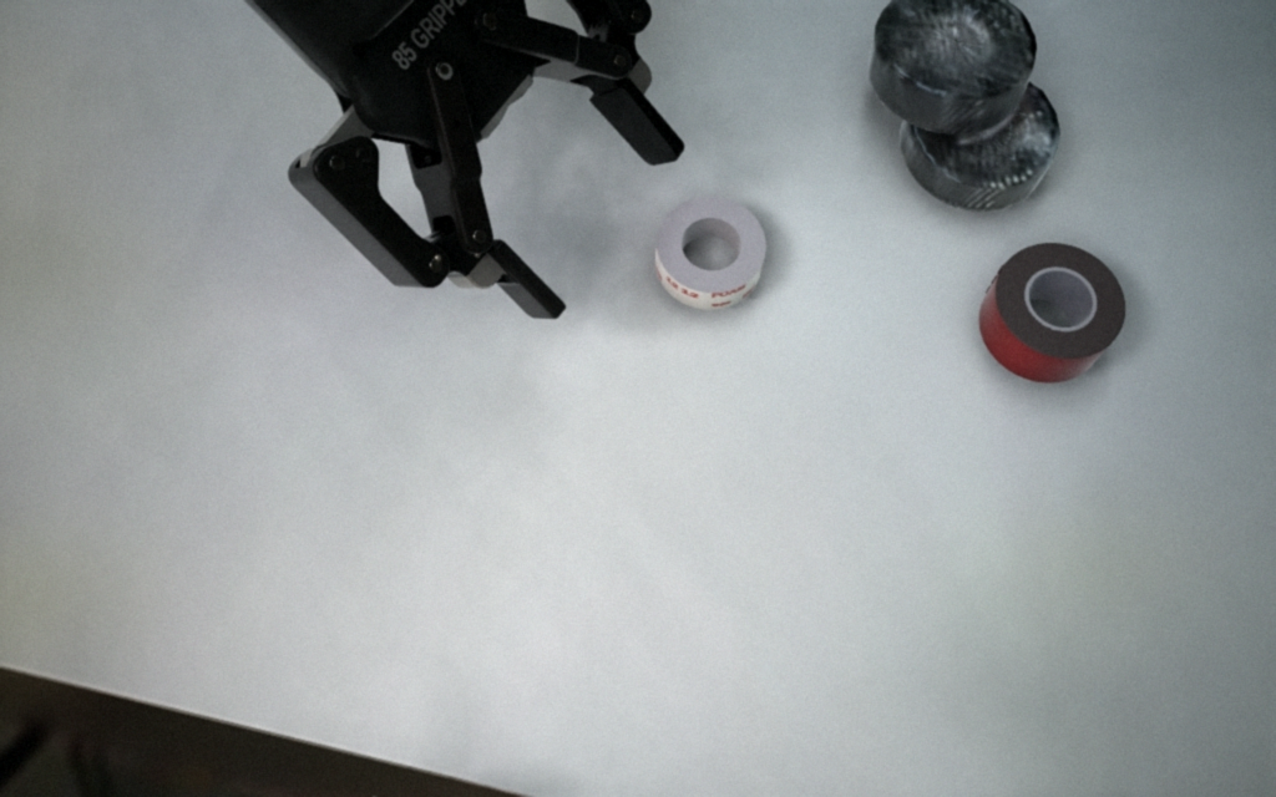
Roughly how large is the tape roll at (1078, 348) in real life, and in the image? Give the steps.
Actual span ≈ 5.8 cm
Edge pixels: (999, 362), (1101, 260)
Apparent span = √((1101 − 999)² + (362 − 260)²) = 144 px
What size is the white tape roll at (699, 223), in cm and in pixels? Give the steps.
Actual span ≈ 4.9 cm
Edge pixels: (710, 196), (710, 310)
Apparent span = 310 − 196 = 114 px
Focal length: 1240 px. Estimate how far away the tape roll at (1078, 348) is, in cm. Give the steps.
Distance = focal length × actual span ÷ apparent span = 1240 × 5.8 ÷ 144 = 49.9 cm
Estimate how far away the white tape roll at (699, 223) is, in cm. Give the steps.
Distance = focal length × actual span ÷ apparent span = 1240 × 4.9 ÷ 114 = 53.3 cm
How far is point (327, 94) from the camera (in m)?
0.56
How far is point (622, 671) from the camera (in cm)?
46.8
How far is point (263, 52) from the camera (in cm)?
56.8
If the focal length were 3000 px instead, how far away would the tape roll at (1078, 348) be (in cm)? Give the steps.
Distance = focal length × actual span ÷ apparent span = 3000 × 5.8 ÷ 144 = 120.8 cm
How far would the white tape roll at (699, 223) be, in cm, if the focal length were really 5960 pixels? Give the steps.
Distance = focal length × actual span ÷ apparent span = 5960 × 4.9 ÷ 114 = 256.2 cm
